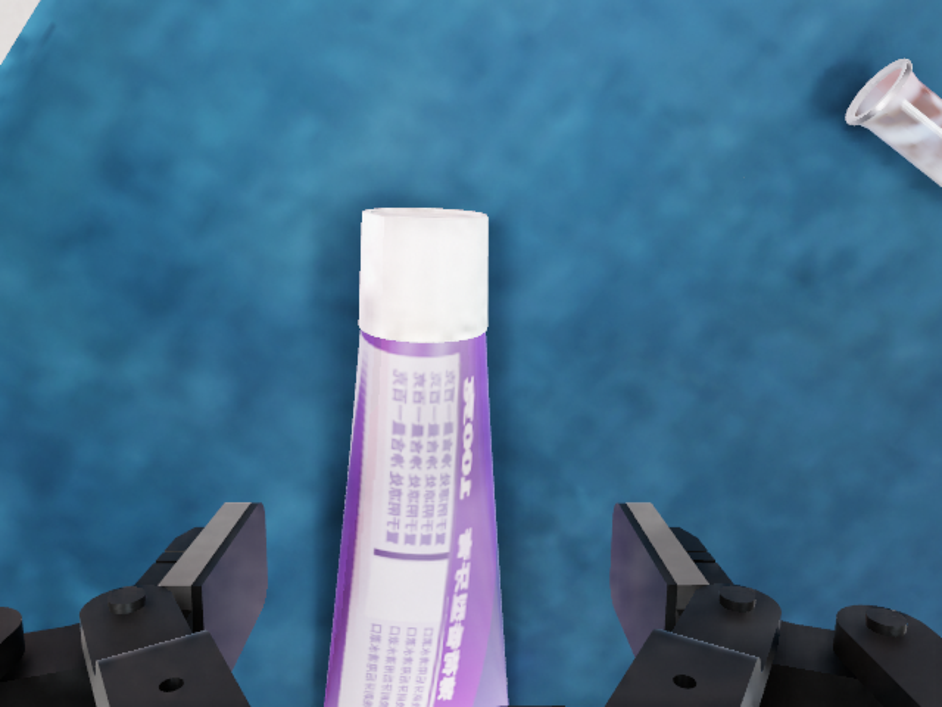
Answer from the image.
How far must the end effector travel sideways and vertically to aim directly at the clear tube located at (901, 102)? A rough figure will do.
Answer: Slide 11cm right and 9cm up.
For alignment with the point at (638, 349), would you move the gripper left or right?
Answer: Right, I think.
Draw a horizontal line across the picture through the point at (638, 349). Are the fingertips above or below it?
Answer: In the picture, the fingertips are below the point at (638, 349).
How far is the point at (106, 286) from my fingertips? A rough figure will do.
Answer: 12cm away.
